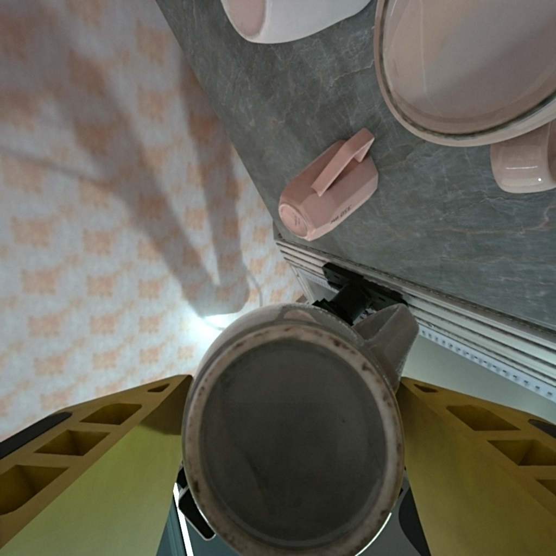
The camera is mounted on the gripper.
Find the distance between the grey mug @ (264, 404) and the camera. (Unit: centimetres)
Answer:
The depth of the grey mug @ (264, 404) is 6.1 centimetres.
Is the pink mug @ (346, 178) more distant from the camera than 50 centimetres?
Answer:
No
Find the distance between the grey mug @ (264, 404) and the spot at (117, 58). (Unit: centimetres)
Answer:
Measured in 3D, the distance from the grey mug @ (264, 404) to the spot at (117, 58) is 60.3 centimetres.
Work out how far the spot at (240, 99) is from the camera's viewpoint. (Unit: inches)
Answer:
The spot at (240, 99) lies at roughly 15.2 inches from the camera.
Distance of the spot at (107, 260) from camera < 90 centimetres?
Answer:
Yes
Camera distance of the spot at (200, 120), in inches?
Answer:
The distance from the camera to the spot at (200, 120) is 20.1 inches.
